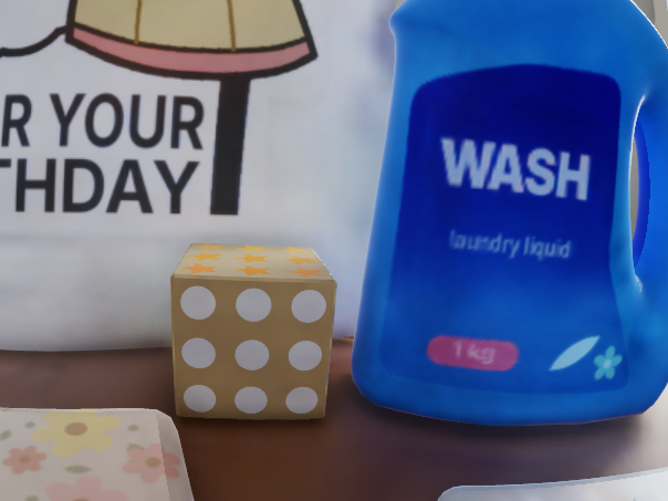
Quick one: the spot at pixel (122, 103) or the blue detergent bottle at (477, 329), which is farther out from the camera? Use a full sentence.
For the blue detergent bottle at (477, 329) versus the spot at pixel (122, 103), the deeper object is the spot at pixel (122, 103).

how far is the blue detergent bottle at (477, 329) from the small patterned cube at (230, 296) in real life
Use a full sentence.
The small patterned cube at (230, 296) and the blue detergent bottle at (477, 329) are 0.085 meters apart.

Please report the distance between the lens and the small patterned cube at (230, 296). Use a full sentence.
Relative to the camera, the small patterned cube at (230, 296) sits at a depth of 0.139 meters.

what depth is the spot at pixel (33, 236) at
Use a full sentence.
The range from the camera to the spot at pixel (33, 236) is 0.160 meters.

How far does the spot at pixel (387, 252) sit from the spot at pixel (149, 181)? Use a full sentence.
In the real scene, the spot at pixel (149, 181) and the spot at pixel (387, 252) are separated by 0.108 meters, point to point.

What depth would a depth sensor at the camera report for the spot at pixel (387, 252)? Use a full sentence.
By my estimate, the spot at pixel (387, 252) is 0.155 meters from the camera.

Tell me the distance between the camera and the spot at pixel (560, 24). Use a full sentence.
Seen from the camera, the spot at pixel (560, 24) lies at a depth of 0.121 meters.

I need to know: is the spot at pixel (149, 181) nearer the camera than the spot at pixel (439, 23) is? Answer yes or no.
No.

